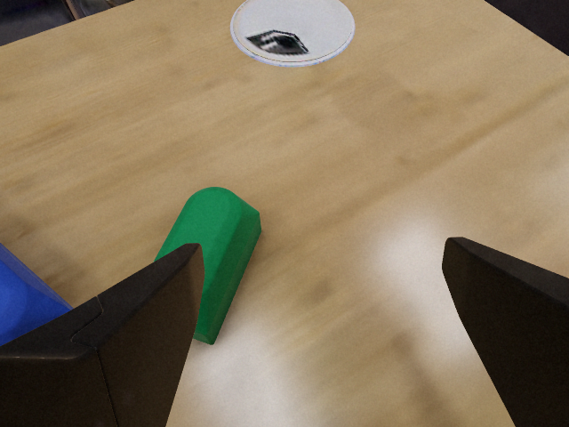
Input: What left/right and up/down correction puts the spot at (372, 100) dead ahead of the jaws? Tell me briefly.
Output: The offset is 0.047 meters to the right and 0.016 meters up.
Input: What lateral correction lines the TCP up with the spot at (485, 181)? Tell me briefly.
Output: 0.105 meters to the right.
Input: Left of the end effector or right of it, where's the spot at (522, 149)? Tell me briefly.
Output: I'm going with right.
Input: Does the TCP fall short of the white disc seen at (316, 31) after 0.1 meters along its heading? Yes or no?
Output: yes
Input: need the TCP aimed at the white disc seen at (316, 31), camera frame up or down? Tell me briefly.
Output: It has to go up to point at the white disc seen at (316, 31).
Input: How far forward until the jaws are level with the spot at (522, 149)? Tell me briefly.
Output: About 0.140 meters along the axis.
